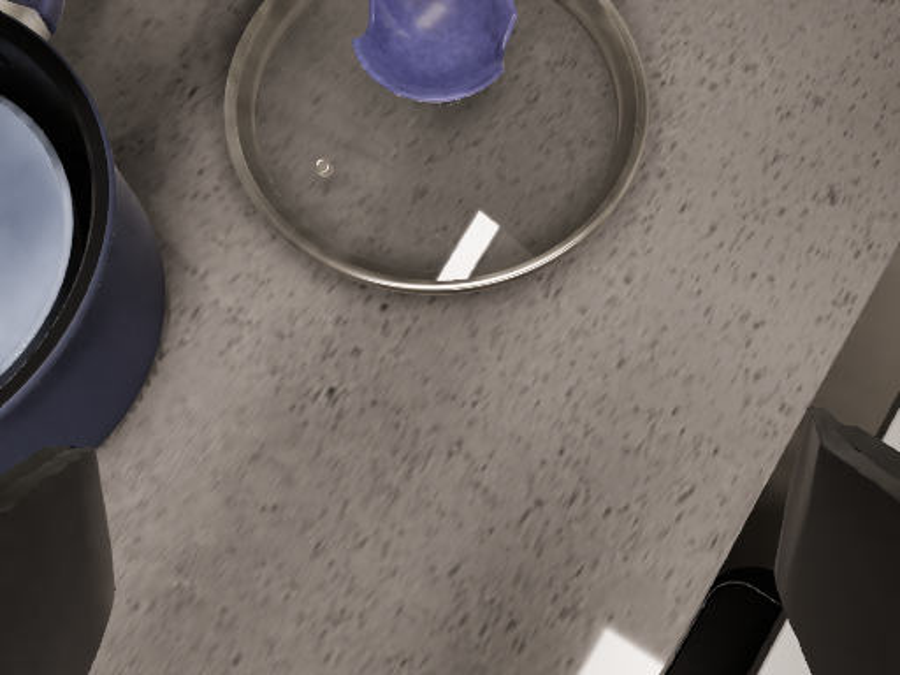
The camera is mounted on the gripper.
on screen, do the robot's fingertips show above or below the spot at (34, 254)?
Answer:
below
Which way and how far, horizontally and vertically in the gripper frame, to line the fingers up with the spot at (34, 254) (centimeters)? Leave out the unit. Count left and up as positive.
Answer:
(15.1, -5.7)
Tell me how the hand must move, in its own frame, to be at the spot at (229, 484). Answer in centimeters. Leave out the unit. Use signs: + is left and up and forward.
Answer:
(7.4, -12.5, 19.3)
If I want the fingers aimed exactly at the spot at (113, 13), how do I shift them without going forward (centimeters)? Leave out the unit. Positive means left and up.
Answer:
(13.6, 1.9)
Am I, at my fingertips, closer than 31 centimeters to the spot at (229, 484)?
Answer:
yep
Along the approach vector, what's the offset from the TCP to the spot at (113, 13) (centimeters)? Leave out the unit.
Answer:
33.2
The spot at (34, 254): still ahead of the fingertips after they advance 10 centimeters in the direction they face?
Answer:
yep
